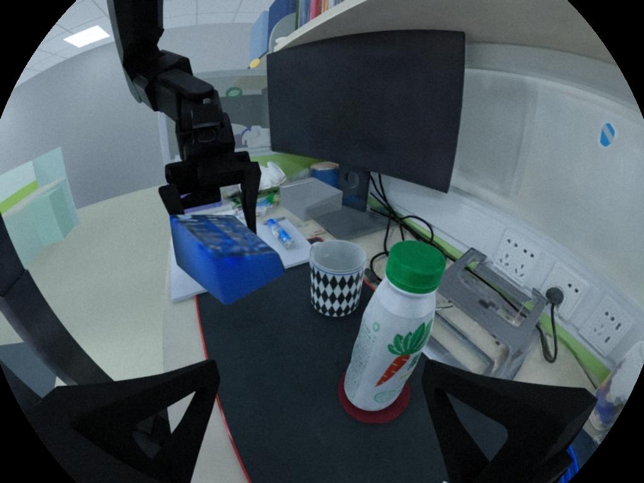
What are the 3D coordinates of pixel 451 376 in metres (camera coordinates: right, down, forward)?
(0.049, 0.051, 0.071)

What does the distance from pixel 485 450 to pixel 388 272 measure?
10.47 inches

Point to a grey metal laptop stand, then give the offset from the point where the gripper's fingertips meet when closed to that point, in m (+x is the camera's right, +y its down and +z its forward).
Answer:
(514, 342), offset (0.274, 0.081, 0.141)

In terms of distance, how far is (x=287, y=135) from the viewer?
65.6cm

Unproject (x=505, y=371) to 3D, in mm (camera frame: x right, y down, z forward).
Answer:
(269, 190, 236)

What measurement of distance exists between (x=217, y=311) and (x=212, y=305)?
0.017m

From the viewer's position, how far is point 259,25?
0.740 meters

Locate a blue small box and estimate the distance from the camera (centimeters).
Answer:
(198, 243), 17.6 centimeters

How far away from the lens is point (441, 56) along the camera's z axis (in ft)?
0.987

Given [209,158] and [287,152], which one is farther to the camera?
[287,152]

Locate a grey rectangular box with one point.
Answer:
(305, 199)

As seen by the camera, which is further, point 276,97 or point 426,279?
point 276,97

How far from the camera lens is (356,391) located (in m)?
0.203

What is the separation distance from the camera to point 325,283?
0.315 meters

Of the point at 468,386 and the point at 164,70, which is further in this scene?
the point at 164,70

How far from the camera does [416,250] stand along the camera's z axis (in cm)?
14.8

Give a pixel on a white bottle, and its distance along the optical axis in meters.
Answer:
(374, 354), 0.167 meters

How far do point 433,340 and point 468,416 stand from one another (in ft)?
0.418

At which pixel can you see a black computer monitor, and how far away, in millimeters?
(410,105), 393 millimeters

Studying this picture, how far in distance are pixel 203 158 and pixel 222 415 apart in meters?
0.293

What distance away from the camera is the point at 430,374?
0.287ft

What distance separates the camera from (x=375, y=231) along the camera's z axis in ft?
1.905
